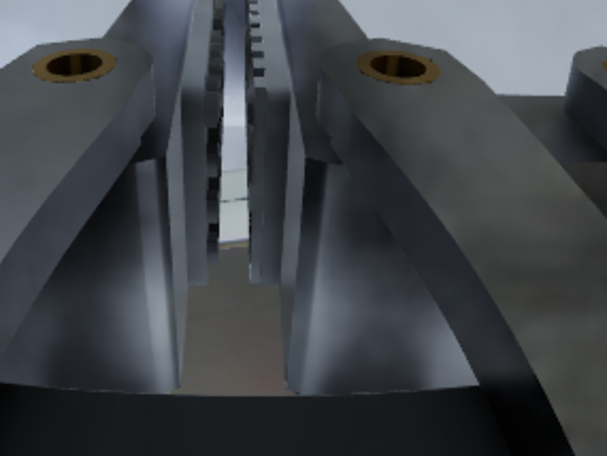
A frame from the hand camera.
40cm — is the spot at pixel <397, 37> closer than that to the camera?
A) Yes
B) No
B
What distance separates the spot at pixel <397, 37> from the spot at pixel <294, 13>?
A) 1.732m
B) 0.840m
B
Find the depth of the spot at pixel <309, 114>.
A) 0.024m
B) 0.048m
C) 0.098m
B
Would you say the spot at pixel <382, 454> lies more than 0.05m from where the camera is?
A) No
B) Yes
A
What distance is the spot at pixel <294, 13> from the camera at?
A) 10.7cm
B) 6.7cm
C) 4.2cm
B
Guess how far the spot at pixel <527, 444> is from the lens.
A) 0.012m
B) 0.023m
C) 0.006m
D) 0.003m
B
